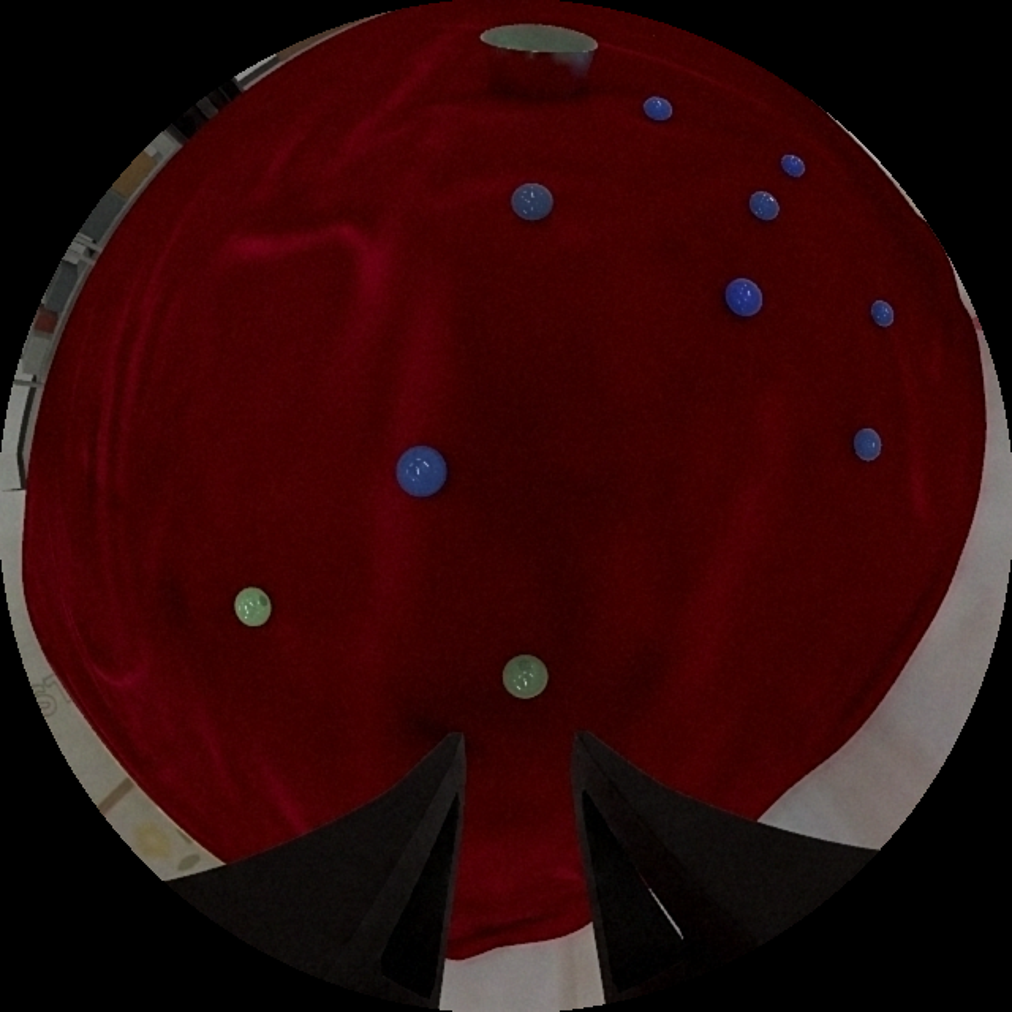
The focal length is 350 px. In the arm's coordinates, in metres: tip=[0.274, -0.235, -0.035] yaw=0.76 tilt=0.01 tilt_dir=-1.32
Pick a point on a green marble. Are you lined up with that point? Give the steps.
Green marble: at (517, 672)
Spot straight below the gripper: (516, 696)
Error right in the image ≈ 0.000 m
Error up in the image ≈ 0.009 m
Image right, in the arm's axes = (cos(yaw), sin(yaw)) = (cos(0.76), sin(0.76)) = (0.725, 0.689)
Image up, in the arm's axes = (-sin(yaw), cos(yaw)) = (-0.689, 0.725)
Move = error right × image right + error up × image up = 0.000 × (0.725, 0.689) + 0.009 × (-0.689, 0.725) = (-0.006, 0.007) m
New position = tip + move = (0.274, -0.235) + (-0.006, 0.007) = (0.268, -0.228) m
Distance to move = √((-0.006)² + 0.007²) = 0.009 m
Lined up (within 0.02 m)? 0.009 < 0.02, so yes
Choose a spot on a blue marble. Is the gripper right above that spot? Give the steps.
Blue marble: at (415, 478)
Spot straight below the gripper: (516, 696)
Error right in the image ≈ -0.026 m
Error up in the image ≈ 0.064 m
Image right, in the arm's axes = (cos(yaw), sin(yaw)) = (cos(0.76), sin(0.76)) = (0.725, 0.689)
Image up, in the arm's axes = (-sin(yaw), cos(yaw)) = (-0.689, 0.725)
Move = error right × image right + error up × image up = -0.026 × (0.725, 0.689) + 0.064 × (-0.689, 0.725) = (-0.063, 0.028) m
New position = tip + move = (0.274, -0.235) + (-0.063, 0.028) = (0.211, -0.207) m
Distance to move = √((-0.063)² + 0.028²) = 0.069 m
Lined up (within 0.02 m)? 0.069 ≥ 0.02, so no
